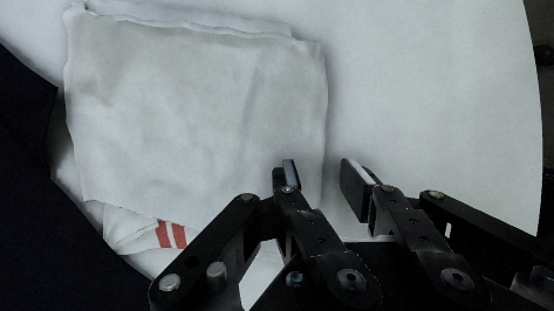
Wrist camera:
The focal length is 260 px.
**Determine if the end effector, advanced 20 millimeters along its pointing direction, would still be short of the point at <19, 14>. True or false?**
True

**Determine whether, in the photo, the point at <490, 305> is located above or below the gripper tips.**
Below

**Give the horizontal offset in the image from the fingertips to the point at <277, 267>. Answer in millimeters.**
left: 22

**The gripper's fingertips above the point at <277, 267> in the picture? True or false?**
True

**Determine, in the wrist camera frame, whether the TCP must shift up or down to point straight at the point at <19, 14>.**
up

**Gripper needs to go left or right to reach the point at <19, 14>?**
left

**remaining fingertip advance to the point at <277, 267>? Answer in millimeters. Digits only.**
13

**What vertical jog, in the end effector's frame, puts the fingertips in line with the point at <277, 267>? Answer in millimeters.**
down: 87

